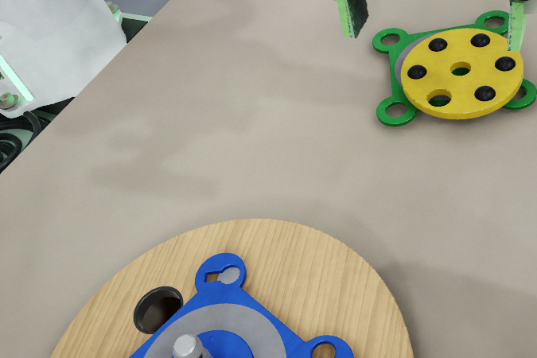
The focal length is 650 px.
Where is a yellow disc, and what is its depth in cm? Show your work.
Position in the image: (480, 55)
Edges: (400, 73), (523, 73)
Size in pixels = 523 − 400 = 123 px
Physical size ≈ 7.4 cm
Distance = focal length × physical size / size in pixels = 650 × 7.4 / 123 = 39.1 cm
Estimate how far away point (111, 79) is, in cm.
51.6
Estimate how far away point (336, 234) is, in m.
0.359
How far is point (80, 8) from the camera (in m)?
0.675
